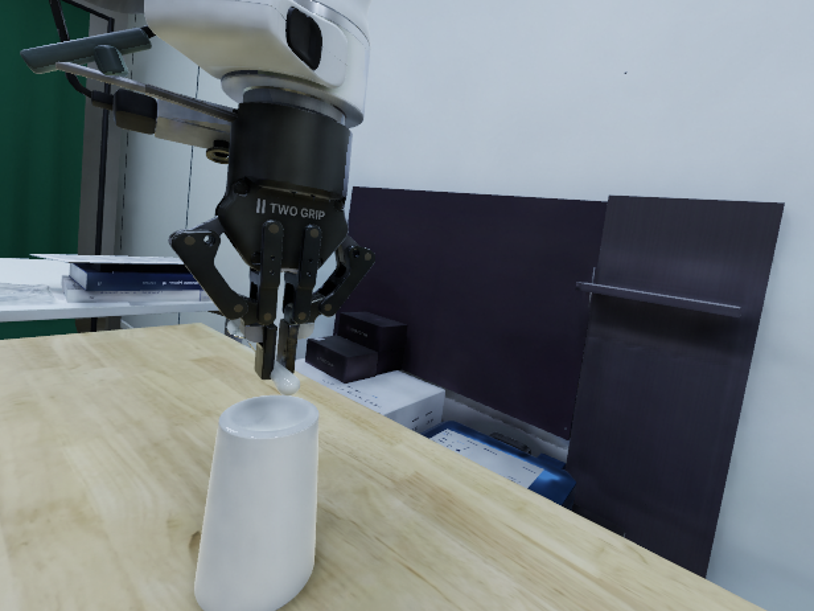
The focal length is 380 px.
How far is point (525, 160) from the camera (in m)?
1.024
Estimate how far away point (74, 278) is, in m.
0.923
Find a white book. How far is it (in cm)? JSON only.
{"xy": [110, 296], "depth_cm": 88.3}
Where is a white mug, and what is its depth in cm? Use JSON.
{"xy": [258, 561], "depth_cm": 25.6}
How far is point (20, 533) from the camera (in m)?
0.301
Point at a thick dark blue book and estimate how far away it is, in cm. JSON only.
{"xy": [142, 282], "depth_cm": 91.4}
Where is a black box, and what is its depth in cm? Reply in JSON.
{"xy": [323, 355], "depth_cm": 108.7}
